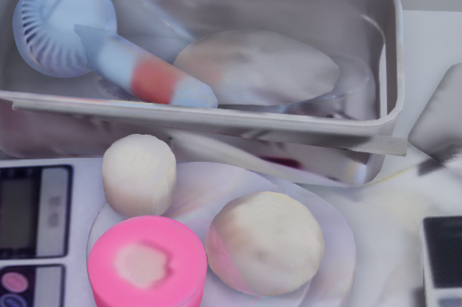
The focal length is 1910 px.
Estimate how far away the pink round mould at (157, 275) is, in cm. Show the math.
True span ≈ 6.2 cm
Edge pixels: (88, 275), (206, 275)
Span in pixels = 206 - 88 = 118 px
Depth = focal length * true span / span in pixels = 1910 * 6.2 / 118 = 100.4 cm
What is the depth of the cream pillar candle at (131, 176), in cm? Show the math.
True span ≈ 4.1 cm
Edge pixels: (102, 176), (176, 176)
Span in pixels = 176 - 102 = 74 px
Depth = focal length * true span / span in pixels = 1910 * 4.1 / 74 = 105.8 cm
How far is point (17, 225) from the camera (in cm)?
108.0
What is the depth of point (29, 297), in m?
1.050
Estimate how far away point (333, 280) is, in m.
1.055
